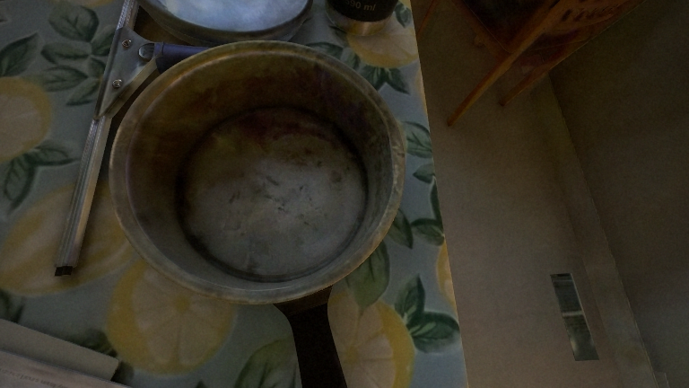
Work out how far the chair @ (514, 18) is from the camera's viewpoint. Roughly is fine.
85 cm
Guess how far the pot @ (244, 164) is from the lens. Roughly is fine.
21 cm
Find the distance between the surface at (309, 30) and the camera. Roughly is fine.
27 cm
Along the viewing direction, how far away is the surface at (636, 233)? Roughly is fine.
91 cm
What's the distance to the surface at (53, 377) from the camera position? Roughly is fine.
15 cm
